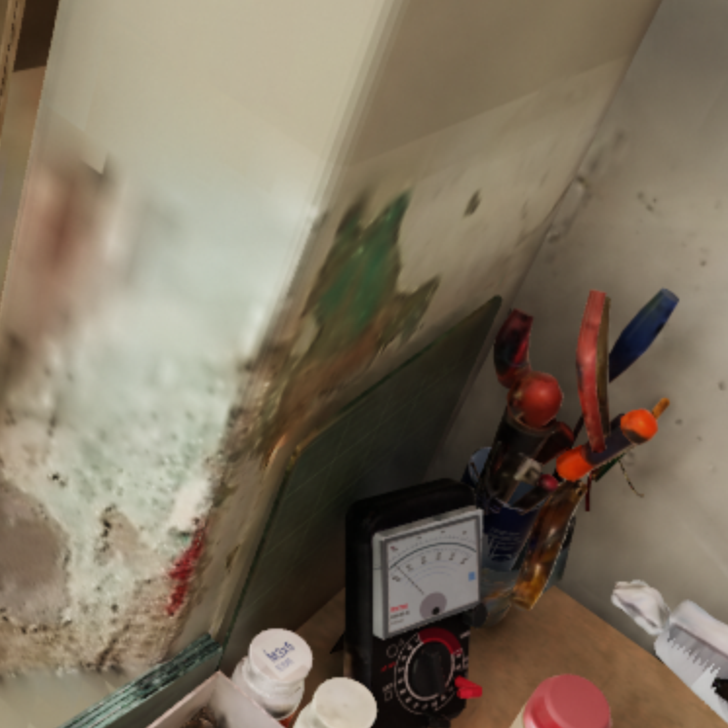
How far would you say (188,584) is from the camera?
713 millimetres

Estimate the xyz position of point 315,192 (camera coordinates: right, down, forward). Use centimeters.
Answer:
(-2.2, -8.1, 55.1)

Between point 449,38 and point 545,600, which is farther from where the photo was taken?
point 545,600

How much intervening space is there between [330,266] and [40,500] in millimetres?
275

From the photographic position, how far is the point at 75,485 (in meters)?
0.728

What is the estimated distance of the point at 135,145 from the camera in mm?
601

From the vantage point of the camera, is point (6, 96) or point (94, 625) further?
point (94, 625)

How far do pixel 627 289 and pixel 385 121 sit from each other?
0.429m

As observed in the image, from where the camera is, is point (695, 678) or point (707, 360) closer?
point (695, 678)

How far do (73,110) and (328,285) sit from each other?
157 mm

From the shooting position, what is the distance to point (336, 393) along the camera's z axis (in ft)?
2.385

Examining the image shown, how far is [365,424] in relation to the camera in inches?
29.60

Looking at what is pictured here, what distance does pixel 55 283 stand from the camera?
2.201 ft

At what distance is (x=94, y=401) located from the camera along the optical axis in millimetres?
690

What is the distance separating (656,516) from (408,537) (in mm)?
280

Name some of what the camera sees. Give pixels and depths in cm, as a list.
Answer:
- orange screwdriver (576, 465): 85.3 cm
- black analog multimeter (403, 574): 81.2 cm

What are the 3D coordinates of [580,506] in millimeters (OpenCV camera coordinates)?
(193, 127, 1024)

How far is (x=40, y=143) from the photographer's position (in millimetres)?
637
